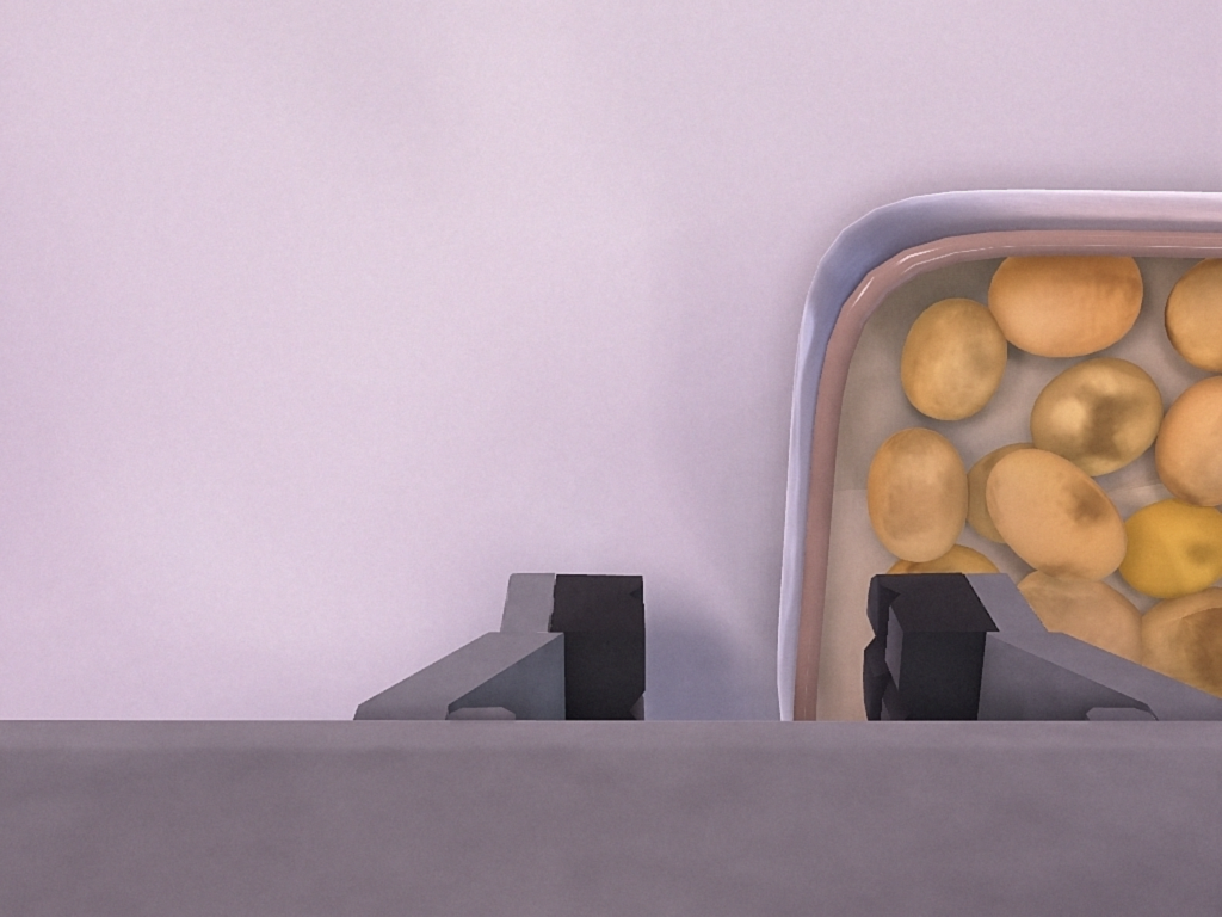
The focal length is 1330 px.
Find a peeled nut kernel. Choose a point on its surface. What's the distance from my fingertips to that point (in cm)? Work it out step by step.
Where the fingertips would meet: at (752, 626), depth ≈ 15.2 cm
Peeled nut kernel: at (909, 522), depth ≈ 18.5 cm
Forward = object depth − fingertip depth = 18.5 − 15.2 = 3.3 cm
Right of the fingertips ≈ 2.5 cm
Down from the fingertips ≈ -1.0 cm
Distance = √(forward² + right² + down²) = √(3.3² + 2.5² + (-1.0)²) = 4.3 cm
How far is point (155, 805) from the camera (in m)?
0.09
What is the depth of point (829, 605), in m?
0.20
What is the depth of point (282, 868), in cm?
8.1
